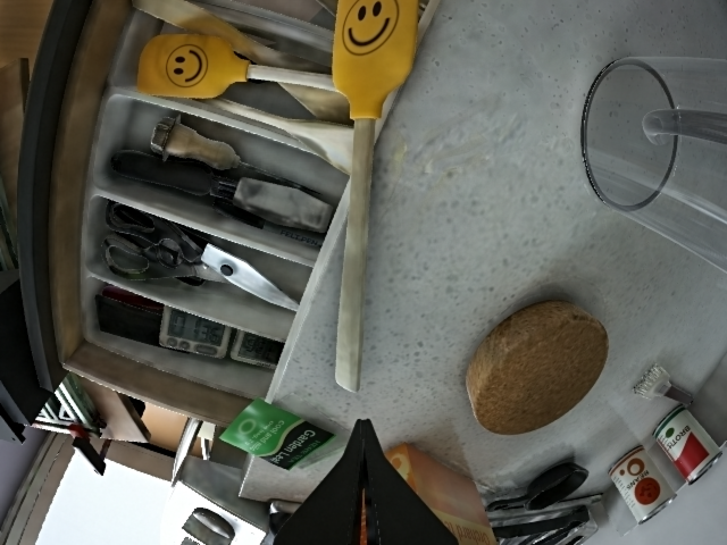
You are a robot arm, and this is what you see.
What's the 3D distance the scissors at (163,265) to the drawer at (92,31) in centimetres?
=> 22.9
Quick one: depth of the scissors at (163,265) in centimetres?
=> 31.0
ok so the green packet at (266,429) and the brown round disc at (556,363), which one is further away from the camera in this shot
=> green packet
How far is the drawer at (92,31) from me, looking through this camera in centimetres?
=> 16.2
